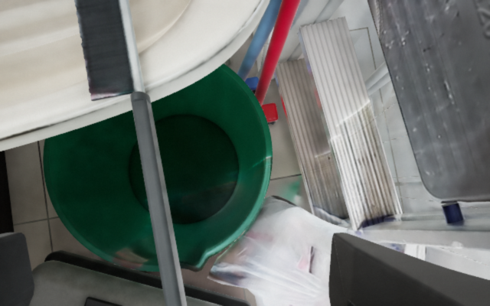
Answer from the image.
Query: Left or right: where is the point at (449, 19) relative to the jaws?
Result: Right, judging by the image.
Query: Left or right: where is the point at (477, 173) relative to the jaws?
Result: Right, judging by the image.
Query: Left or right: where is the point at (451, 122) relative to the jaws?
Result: Right, judging by the image.
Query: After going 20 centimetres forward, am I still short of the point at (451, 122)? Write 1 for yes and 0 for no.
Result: 1
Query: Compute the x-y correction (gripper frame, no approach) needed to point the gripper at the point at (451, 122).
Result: Shift 8.1 inches right and 2.1 inches down.
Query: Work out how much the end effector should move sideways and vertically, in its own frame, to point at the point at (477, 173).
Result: You'd move 8.7 inches right and 3.6 inches down.
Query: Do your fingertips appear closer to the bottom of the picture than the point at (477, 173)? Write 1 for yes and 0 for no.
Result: 1.
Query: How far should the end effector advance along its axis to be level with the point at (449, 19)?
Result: Roughly 12.6 inches.
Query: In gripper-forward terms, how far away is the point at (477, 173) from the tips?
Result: Close to 11.2 inches.
